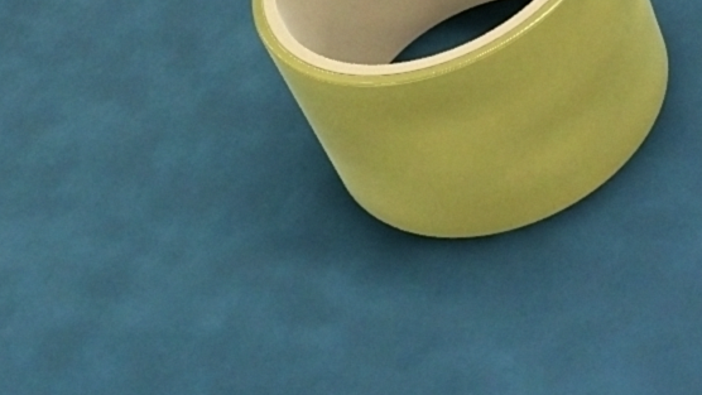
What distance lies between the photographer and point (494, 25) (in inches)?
18.43

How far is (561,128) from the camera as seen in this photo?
40.2 centimetres

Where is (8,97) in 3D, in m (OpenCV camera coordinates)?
(-0.100, -0.029, 0.526)

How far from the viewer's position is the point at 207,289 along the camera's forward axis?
44.5 centimetres

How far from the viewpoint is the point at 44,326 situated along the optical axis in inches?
18.02

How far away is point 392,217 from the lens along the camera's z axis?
0.431 m

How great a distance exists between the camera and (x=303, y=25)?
1.433 ft

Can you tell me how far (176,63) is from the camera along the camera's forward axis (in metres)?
0.507

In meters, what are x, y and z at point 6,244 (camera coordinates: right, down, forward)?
(-0.092, 0.013, 0.484)

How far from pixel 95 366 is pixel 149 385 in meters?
0.018

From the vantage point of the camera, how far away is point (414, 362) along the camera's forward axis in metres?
0.405

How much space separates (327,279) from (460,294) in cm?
3.6

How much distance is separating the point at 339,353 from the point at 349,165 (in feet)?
0.146

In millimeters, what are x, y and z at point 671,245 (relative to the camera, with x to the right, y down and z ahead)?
(71, 11, 400)

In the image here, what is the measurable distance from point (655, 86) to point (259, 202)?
0.105 meters

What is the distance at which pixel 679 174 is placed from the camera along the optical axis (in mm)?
412
